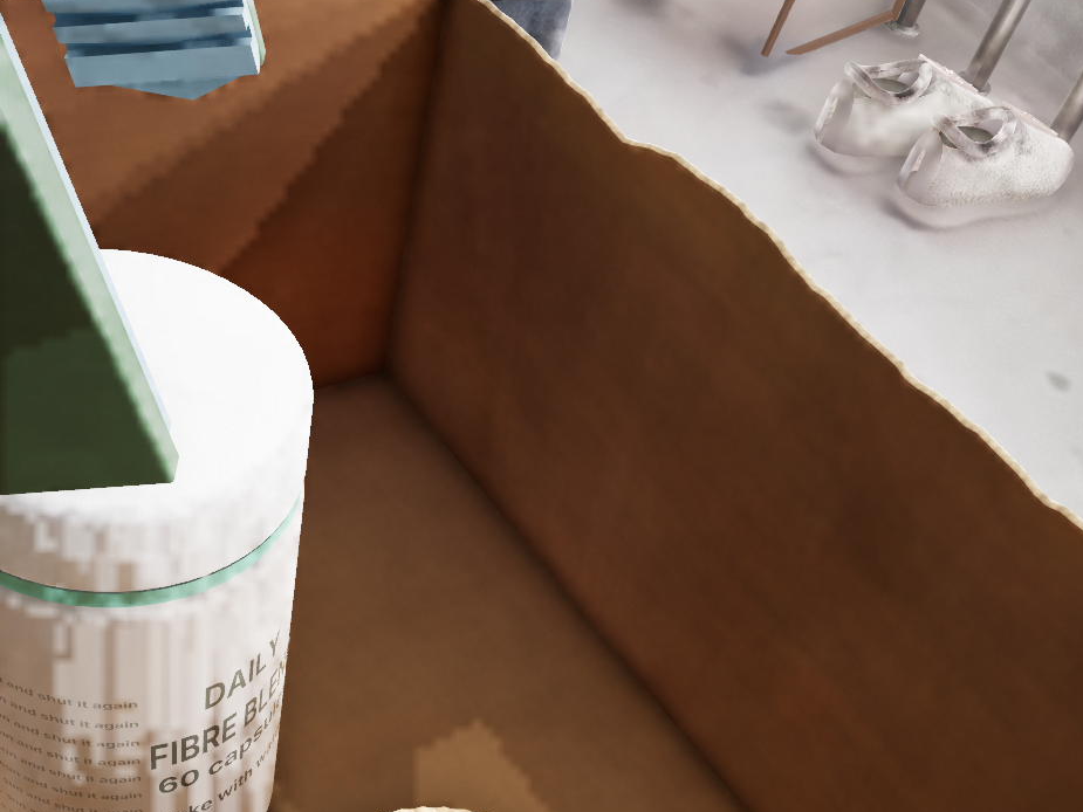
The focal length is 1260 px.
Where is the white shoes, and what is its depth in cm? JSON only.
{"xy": [961, 156], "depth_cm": 135.2}
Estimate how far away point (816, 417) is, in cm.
21.6
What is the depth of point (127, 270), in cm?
17.2
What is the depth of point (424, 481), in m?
0.306
